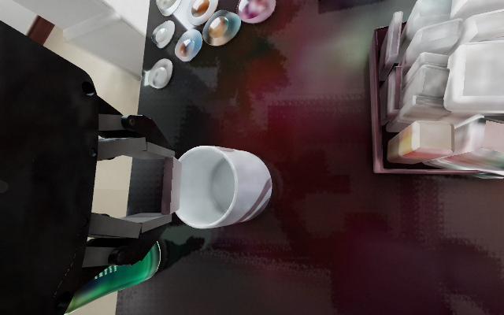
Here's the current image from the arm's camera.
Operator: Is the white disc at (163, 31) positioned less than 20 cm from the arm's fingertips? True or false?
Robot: False
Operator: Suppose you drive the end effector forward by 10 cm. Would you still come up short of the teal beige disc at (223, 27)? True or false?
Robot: True
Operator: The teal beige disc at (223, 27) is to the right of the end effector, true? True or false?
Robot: True
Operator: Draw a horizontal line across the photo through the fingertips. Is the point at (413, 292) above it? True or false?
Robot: False.
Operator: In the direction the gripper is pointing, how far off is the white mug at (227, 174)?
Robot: Approx. 0.125 m.
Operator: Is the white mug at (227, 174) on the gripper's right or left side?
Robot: My answer: right.
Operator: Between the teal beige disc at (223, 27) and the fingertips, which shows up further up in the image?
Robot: In the image, the teal beige disc at (223, 27) appears further up.
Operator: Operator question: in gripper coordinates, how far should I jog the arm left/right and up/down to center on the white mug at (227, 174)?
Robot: The gripper should go 0.031 m right and 0.016 m up.
